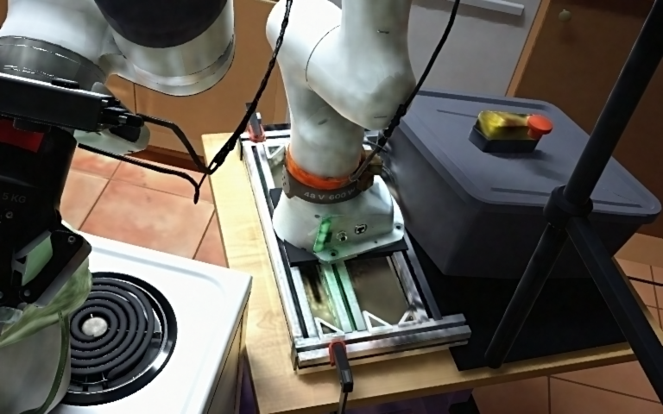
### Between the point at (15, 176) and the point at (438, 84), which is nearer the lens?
point at (15, 176)

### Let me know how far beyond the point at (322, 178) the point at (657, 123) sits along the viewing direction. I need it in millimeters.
912

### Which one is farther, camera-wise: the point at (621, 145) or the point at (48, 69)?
point at (621, 145)

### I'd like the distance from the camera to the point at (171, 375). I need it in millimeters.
860

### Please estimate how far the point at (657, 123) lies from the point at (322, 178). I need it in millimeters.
1302

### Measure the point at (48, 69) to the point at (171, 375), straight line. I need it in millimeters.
448

